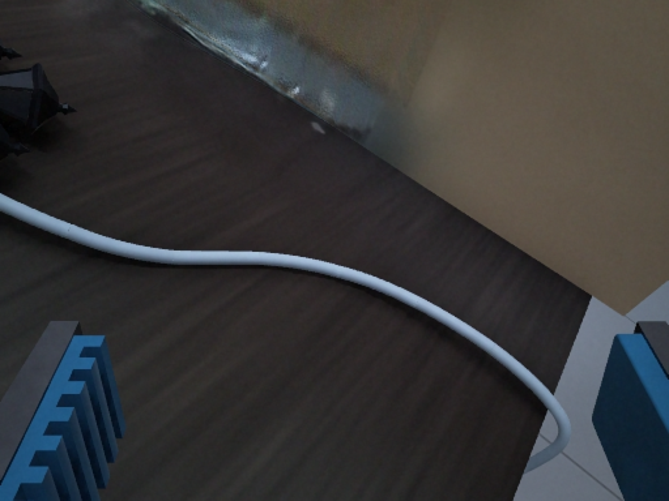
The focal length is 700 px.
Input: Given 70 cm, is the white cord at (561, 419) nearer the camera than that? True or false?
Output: true
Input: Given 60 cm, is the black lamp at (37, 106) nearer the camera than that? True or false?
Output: true
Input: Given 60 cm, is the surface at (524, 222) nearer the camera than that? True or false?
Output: true
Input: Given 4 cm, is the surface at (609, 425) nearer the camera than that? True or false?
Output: false
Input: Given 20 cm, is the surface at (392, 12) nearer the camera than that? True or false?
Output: false
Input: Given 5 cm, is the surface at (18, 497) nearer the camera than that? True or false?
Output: false
